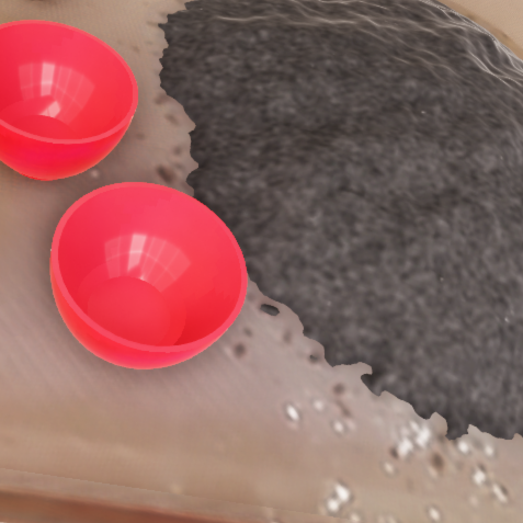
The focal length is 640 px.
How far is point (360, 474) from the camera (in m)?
0.15
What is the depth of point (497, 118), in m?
0.20
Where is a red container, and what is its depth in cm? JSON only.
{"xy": [143, 258], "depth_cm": 15.4}
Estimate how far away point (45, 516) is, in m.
0.11
